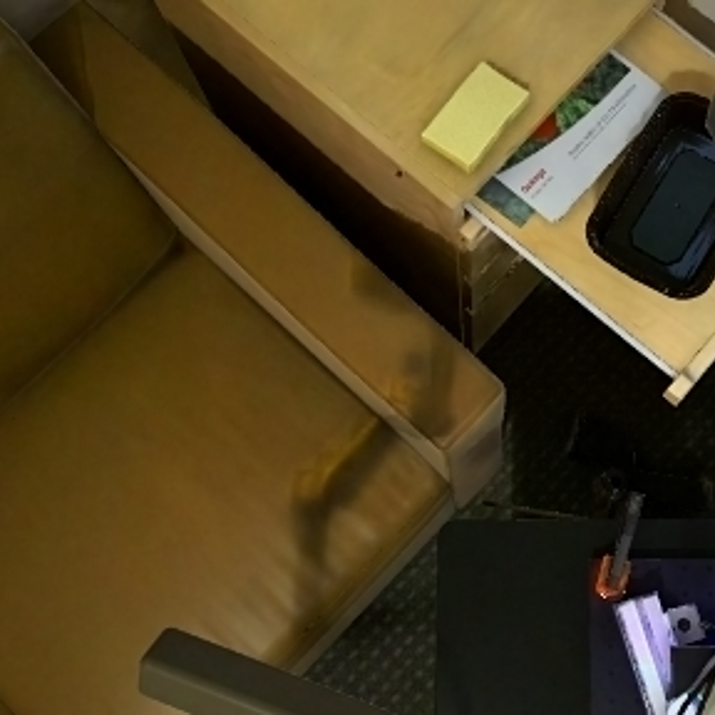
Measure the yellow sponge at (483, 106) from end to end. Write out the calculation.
Real size ≈ 11.4 cm
Opposite edges: (444, 155), (506, 79)
Size in pixels = √((506 − 444)² + (155 − 79)²) = 98 px
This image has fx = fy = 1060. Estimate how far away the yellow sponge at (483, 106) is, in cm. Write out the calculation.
Distance = focal length × real size / size in pixels = 1060 × 11.4 / 98 = 123.3 cm
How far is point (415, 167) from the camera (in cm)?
118.5
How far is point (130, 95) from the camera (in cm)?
124.3
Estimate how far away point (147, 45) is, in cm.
147.7
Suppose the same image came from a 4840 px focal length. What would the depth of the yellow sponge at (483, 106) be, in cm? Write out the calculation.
Distance = focal length × real size / size in pixels = 4840 × 11.4 / 98 = 563.0 cm
